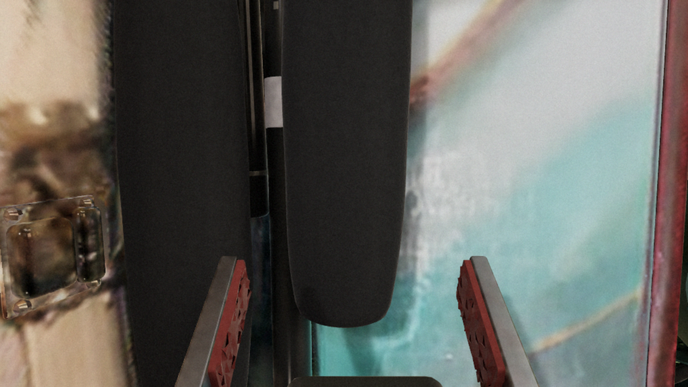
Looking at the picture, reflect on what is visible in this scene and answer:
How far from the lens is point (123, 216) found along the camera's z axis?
191mm

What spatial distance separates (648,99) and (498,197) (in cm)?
7.3

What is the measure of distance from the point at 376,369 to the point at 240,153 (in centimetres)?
13.5

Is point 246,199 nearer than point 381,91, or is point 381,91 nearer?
point 381,91

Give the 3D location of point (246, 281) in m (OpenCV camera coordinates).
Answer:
(-0.032, 0.028, 0.144)

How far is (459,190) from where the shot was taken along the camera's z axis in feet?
0.709

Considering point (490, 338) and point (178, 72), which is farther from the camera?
point (178, 72)

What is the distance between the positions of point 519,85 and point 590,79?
0.029 m

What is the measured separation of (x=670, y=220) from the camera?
0.190m

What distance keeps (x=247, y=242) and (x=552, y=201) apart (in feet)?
0.460

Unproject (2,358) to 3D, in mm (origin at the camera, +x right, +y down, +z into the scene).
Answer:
(-115, 56, 151)

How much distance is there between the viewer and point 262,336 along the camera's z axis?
10.19 inches

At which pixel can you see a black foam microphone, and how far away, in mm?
[349, 71], 171 mm

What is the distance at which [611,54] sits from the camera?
0.191m

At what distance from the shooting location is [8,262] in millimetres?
149

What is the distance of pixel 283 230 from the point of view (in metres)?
0.223

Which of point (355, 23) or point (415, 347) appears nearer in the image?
point (355, 23)

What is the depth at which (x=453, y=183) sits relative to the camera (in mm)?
216
